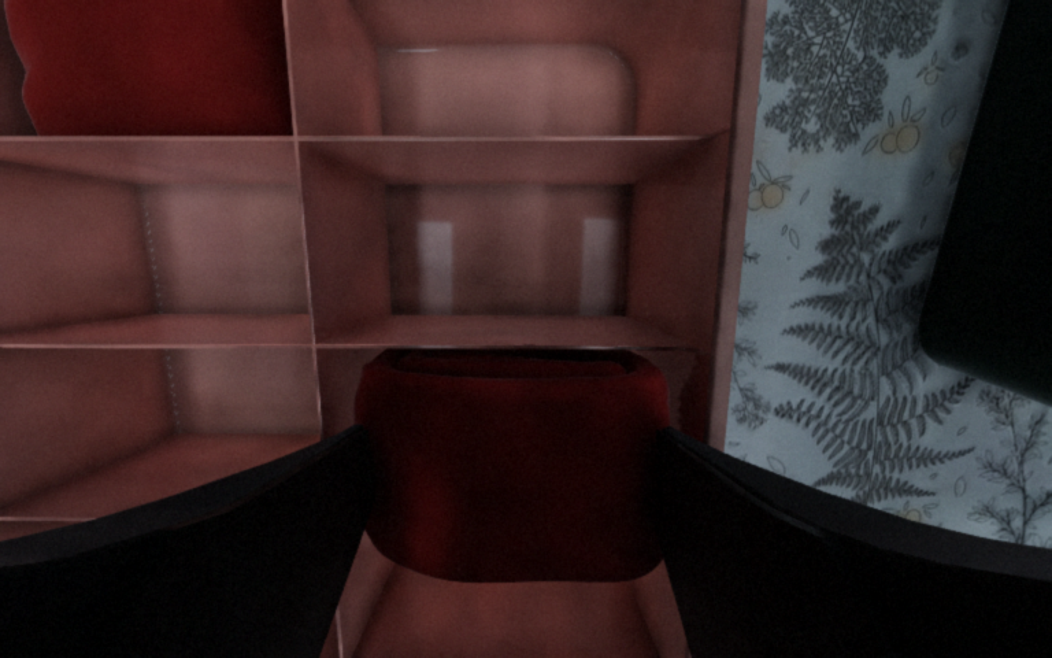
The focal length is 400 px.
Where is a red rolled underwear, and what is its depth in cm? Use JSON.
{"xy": [534, 476], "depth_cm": 10.1}
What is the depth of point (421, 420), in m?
0.103
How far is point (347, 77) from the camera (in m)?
0.142
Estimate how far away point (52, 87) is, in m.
0.127
